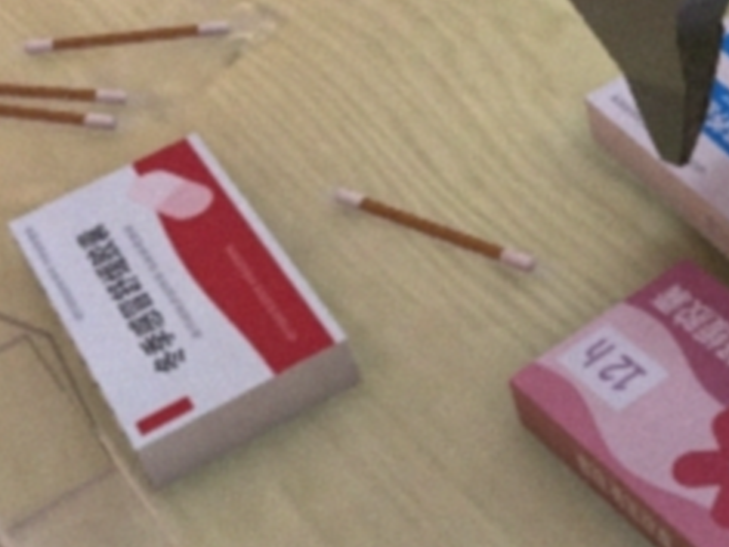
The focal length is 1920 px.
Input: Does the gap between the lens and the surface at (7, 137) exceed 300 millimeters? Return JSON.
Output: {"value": true}
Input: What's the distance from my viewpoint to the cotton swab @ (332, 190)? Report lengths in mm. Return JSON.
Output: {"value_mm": 662}
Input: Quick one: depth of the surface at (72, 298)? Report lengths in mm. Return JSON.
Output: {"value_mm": 627}
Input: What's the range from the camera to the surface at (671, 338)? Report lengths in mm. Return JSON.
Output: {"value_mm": 551}
